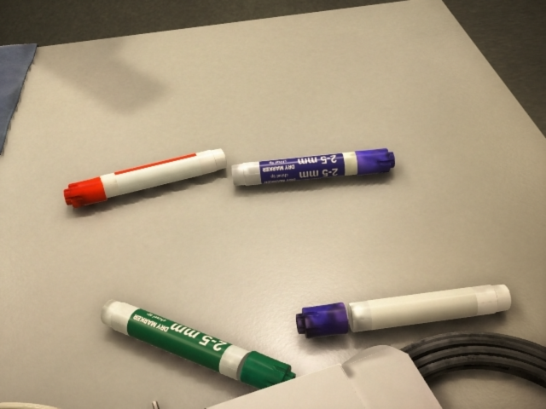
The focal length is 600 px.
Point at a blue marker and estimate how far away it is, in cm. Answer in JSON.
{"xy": [256, 175], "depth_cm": 44.8}
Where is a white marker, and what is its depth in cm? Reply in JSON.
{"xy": [381, 317], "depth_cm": 35.3}
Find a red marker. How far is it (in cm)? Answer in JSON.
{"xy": [129, 180], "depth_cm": 44.9}
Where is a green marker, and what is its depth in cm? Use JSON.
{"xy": [159, 337], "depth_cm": 35.2}
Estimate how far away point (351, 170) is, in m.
0.452
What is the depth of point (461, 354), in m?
0.341
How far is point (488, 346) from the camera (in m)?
0.345
